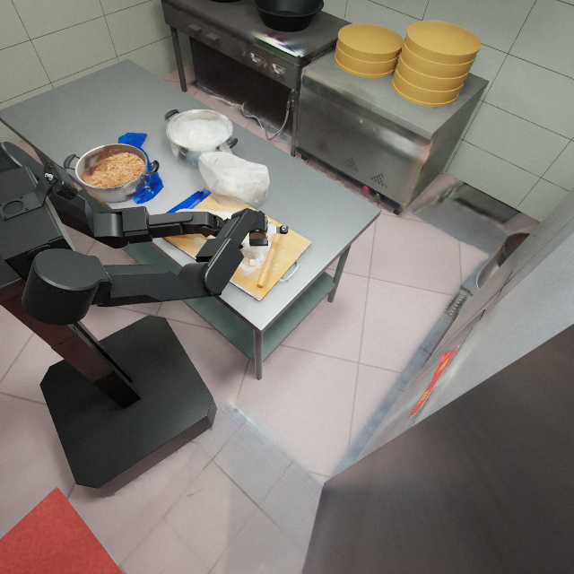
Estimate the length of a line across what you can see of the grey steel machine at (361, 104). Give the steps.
Actual size ≈ 115.2 cm
Edge pixels: (302, 74), (451, 152)
Apparent size = sqrt((451 - 302)^2 + (152 - 74)^2) = 168 px
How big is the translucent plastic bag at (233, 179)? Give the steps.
Actual size ≈ 30.5 cm
Edge pixels: (199, 158), (265, 199)
Apparent size = sqrt((265 - 199)^2 + (199 - 158)^2) = 78 px
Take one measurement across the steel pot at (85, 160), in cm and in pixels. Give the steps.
Actual size ≈ 28.5 cm
Edge pixels: (87, 190), (133, 146)
Apparent size = sqrt((133 - 87)^2 + (190 - 146)^2) = 64 px
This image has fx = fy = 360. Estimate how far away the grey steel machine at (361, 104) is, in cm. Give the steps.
Distance from the camera = focal length * actual size / apparent size = 360 * 115.2 / 168 = 246.9 cm
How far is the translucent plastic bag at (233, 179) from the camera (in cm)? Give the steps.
Distance from the camera = focal length * actual size / apparent size = 360 * 30.5 / 78 = 140.8 cm
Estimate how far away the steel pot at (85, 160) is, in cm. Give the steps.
Distance from the camera = focal length * actual size / apparent size = 360 * 28.5 / 64 = 160.3 cm
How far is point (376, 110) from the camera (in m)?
2.088
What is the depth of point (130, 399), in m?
1.564
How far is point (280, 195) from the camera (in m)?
1.617
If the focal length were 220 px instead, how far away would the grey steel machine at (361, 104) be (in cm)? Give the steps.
Distance from the camera = focal length * actual size / apparent size = 220 * 115.2 / 168 = 150.9 cm
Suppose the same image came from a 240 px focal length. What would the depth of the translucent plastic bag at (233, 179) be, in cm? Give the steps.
Distance from the camera = focal length * actual size / apparent size = 240 * 30.5 / 78 = 93.8 cm
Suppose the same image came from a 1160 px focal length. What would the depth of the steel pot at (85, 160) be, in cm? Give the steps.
Distance from the camera = focal length * actual size / apparent size = 1160 * 28.5 / 64 = 516.6 cm
